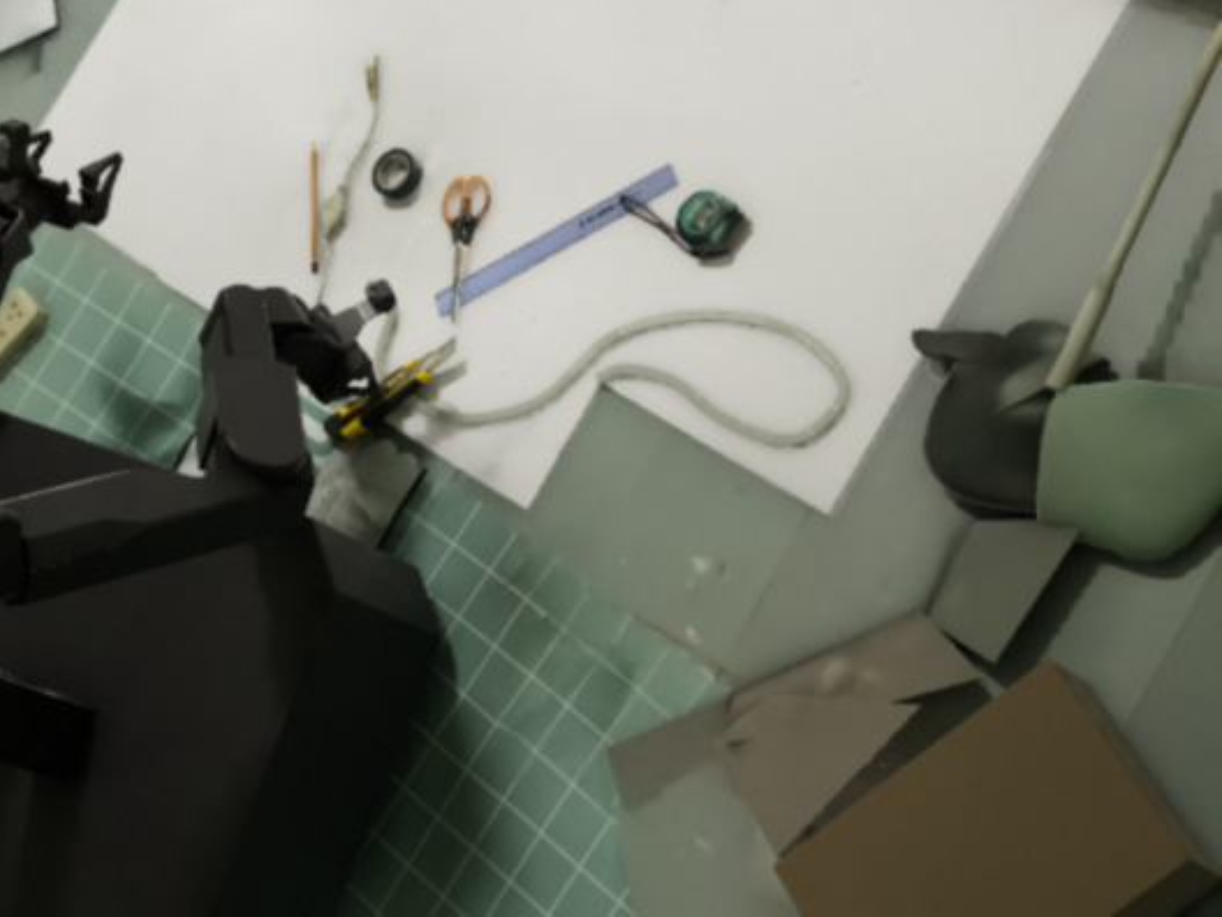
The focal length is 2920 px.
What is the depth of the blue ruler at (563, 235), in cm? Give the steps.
True span: about 28.1 cm
Endpoints: (460, 294), (674, 173)
Apparent span = sqrt((674 - 460)^2 + (294 - 173)^2) = 246 px
Distance from the camera = focal length * true span / apparent span = 2920 * 28.1 / 246 = 333.5 cm
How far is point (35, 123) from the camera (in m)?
3.691
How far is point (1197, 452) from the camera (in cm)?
271.8
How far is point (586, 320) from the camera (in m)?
3.168
